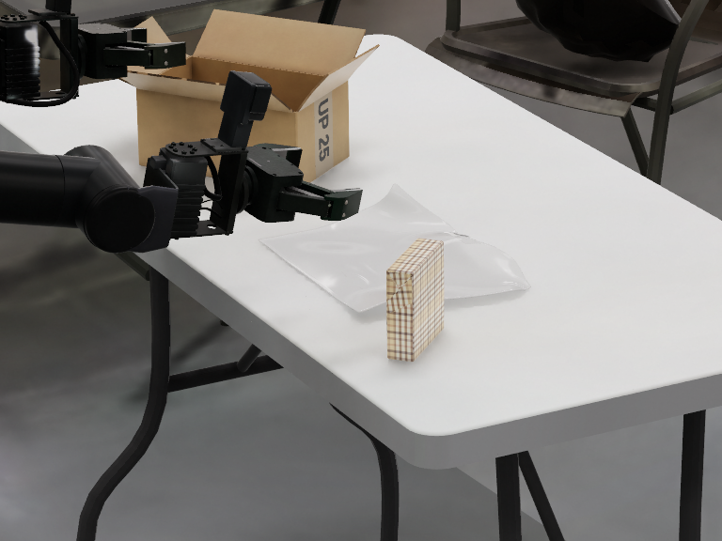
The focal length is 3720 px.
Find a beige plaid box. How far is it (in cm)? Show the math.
Pixel: (423, 306)
Edges: (415, 240), (415, 358)
Apparent size = 358 - 240 = 118 px
True size ~ 13.1 cm
Distance = focal length * true size / apparent size = 3720 * 13.1 / 118 = 413.0 cm
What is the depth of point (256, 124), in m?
4.413
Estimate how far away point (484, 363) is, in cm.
392.0
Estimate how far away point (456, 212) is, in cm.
434.1
